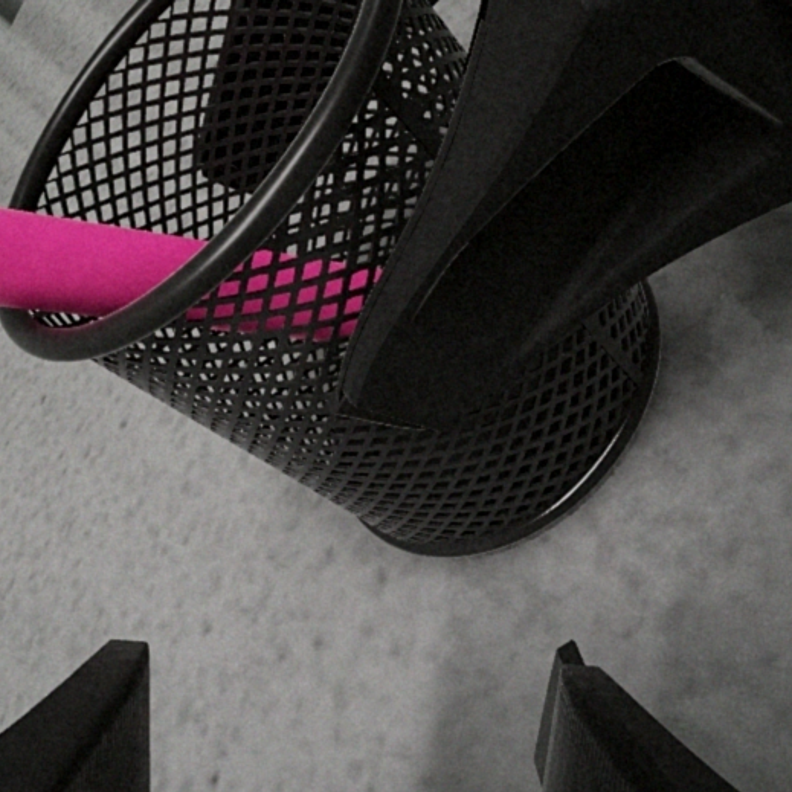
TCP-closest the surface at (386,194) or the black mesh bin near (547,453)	the black mesh bin near (547,453)
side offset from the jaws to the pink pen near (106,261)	1.6 inches left
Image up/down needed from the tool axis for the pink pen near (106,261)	up
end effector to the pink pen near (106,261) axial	2.3 inches
